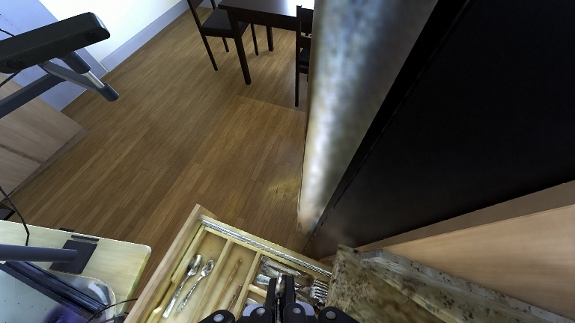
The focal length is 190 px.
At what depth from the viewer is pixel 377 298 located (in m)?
0.423

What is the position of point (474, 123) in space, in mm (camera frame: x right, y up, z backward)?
(114, 23, -117)

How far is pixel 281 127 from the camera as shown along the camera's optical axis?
5.982 feet

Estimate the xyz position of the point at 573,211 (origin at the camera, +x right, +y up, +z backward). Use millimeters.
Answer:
(180, -32, -120)

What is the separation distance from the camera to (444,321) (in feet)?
1.319

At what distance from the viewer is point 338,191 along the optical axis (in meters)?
0.289

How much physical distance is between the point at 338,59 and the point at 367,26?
0.071ft

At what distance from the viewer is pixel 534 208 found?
0.447 feet

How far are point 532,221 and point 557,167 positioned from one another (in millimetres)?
47

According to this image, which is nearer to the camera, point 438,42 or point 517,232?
point 438,42

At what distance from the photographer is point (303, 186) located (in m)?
0.305

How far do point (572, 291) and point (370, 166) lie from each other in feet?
0.942

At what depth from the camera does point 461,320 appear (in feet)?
1.319

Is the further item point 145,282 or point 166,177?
point 166,177

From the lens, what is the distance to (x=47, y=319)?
49.1cm

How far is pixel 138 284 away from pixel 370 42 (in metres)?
1.735

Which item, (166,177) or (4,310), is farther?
(166,177)
